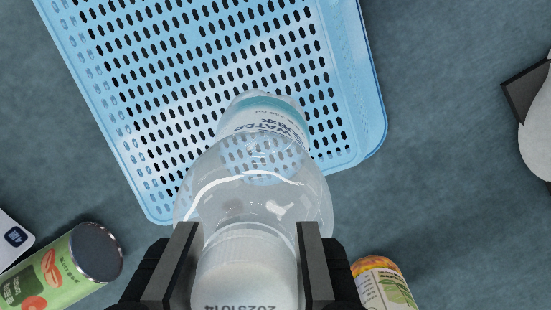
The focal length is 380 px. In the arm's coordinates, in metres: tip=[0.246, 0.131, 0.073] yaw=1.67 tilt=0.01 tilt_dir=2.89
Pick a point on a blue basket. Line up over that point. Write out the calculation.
Blue basket: pixel (363, 143)
Where the gripper would land: (251, 228)
Error right in the picture ~ 0.078 m
Error up in the picture ~ -0.025 m (measured parallel to the ground, though from here the point appears above the landing spot)
Picture right, in the arm's axes = (cos(yaw), sin(yaw)) = (cos(1.67), sin(1.67)) = (-0.099, 0.995)
Picture up, in the arm's axes = (-sin(yaw), cos(yaw)) = (-0.995, -0.099)
Move = error right * picture right + error up * picture up = 0.078 * (-0.099, 0.995) + (-0.025) * (-0.995, -0.099) = (0.017, 0.080) m
Target = tip + move = (0.246, 0.131) + (0.017, 0.080) = (0.263, 0.211) m
Length of the move = sqrt(0.017**2 + 0.080**2) = 0.082 m
Already lined up (within 0.02 m)? 0.082 >= 0.02, so no
